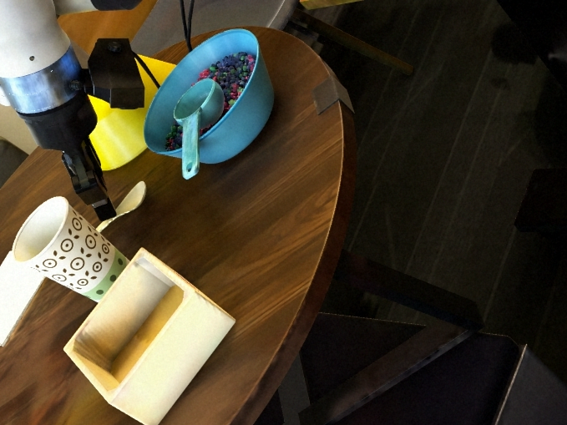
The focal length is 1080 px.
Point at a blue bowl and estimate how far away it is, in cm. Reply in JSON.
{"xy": [256, 112], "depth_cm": 117.8}
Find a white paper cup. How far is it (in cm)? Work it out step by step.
Pixel: (94, 258)
Endpoints: (49, 277), (90, 224)
Apparent size = √((90 - 49)² + (277 - 224)²) = 67 px
Physical size ≈ 7.3 cm
Depth = focal length × physical size / apparent size = 1080 × 7.3 / 67 = 117.7 cm
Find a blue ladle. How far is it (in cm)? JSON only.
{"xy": [195, 102], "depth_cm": 123.2}
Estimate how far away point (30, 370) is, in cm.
124.5
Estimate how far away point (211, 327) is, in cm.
103.3
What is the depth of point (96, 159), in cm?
123.3
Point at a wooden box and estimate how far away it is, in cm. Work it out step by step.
Pixel: (170, 330)
Endpoints: (103, 396), (190, 283)
Apparent size = √((190 - 103)² + (396 - 283)²) = 143 px
Physical size ≈ 13.4 cm
Depth = focal length × physical size / apparent size = 1080 × 13.4 / 143 = 101.2 cm
